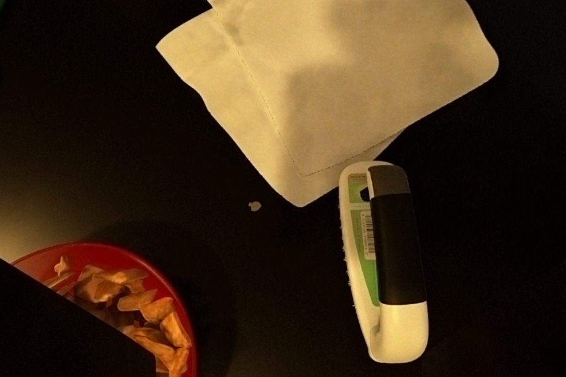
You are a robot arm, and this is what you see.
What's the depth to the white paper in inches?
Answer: 11.1
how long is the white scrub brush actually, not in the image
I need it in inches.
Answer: 4.1
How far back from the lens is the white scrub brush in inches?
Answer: 6.8
